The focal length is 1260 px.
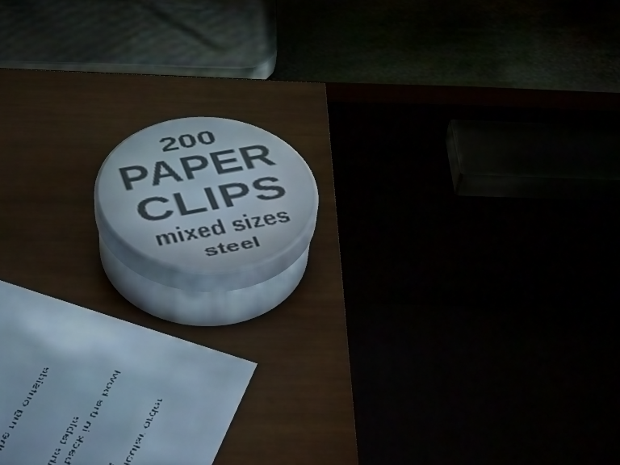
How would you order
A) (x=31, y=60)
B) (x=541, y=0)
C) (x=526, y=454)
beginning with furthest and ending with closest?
1. (x=541, y=0)
2. (x=31, y=60)
3. (x=526, y=454)

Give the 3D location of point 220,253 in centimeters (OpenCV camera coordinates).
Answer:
(-4.1, 0.9, 57.9)

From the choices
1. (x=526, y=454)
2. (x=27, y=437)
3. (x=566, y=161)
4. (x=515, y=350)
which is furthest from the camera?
(x=515, y=350)

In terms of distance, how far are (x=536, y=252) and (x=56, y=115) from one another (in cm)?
32.8

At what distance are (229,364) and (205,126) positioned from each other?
127 millimetres

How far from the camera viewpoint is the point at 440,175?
0.78 metres

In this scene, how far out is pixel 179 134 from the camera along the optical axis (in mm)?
632

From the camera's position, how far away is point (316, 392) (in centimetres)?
58.0

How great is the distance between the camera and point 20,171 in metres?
0.66

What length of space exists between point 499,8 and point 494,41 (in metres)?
0.07

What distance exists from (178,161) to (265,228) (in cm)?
6.0

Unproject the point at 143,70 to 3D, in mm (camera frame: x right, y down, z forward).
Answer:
(-175, -169, 1324)

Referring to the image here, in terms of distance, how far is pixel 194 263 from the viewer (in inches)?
22.55

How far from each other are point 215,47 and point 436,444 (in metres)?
0.68

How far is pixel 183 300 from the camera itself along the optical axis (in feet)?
1.93

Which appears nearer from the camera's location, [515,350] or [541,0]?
[515,350]

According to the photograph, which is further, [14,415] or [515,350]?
[515,350]

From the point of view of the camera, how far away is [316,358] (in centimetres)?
59.4

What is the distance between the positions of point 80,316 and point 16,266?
46mm

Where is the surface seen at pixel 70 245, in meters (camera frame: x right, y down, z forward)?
(-0.119, 0.006, 0.629)

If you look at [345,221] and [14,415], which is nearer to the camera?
[14,415]

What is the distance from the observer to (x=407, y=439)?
30.95 inches

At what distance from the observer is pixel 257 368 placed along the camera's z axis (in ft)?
1.93
